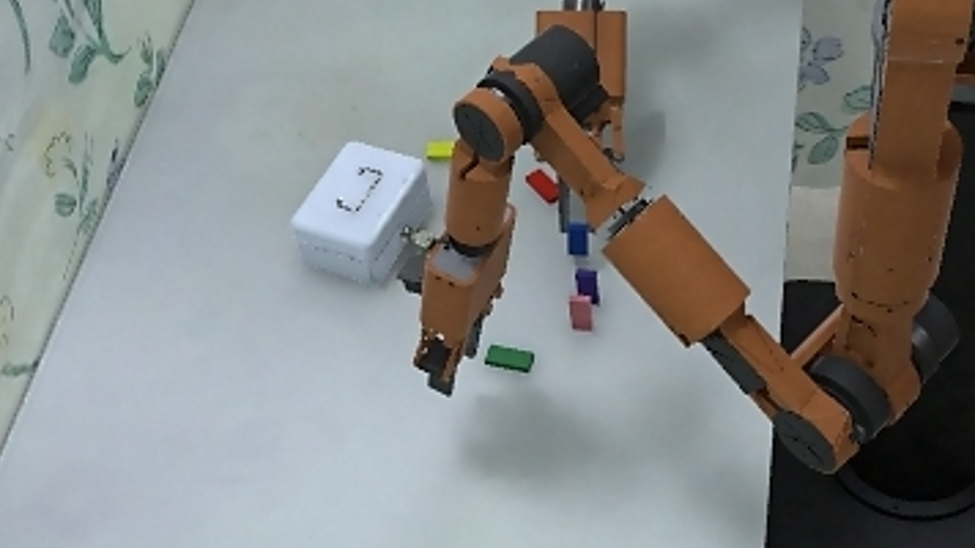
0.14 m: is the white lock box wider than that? No
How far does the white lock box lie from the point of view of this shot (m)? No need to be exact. 1.5 m or so.
